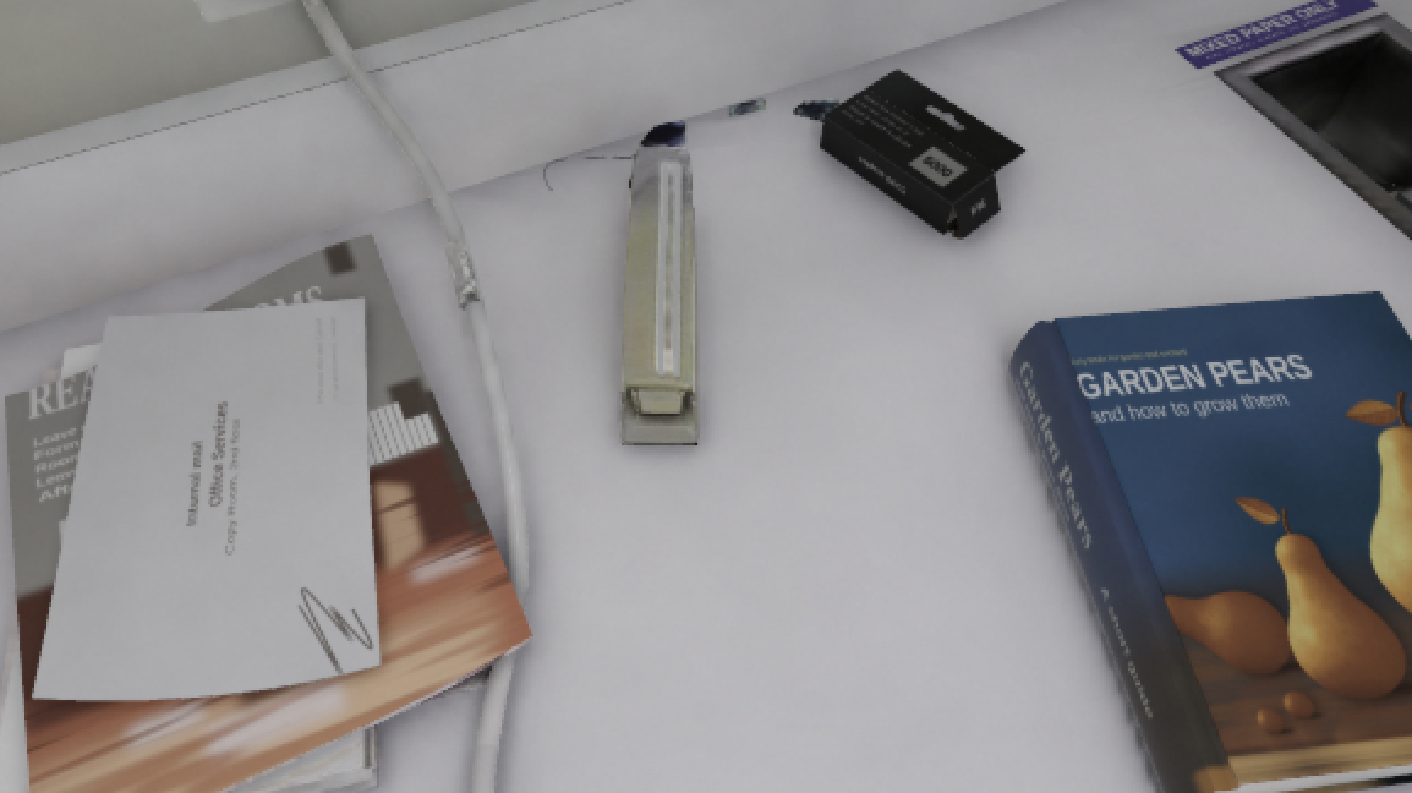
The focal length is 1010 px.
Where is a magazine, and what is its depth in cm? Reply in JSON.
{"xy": [138, 781], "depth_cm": 41.7}
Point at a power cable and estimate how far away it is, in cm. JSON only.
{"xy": [520, 547], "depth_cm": 48.8}
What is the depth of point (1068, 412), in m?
0.501
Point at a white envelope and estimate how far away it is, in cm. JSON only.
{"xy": [194, 578], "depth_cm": 46.8}
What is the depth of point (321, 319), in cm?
55.2
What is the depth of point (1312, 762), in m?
0.405
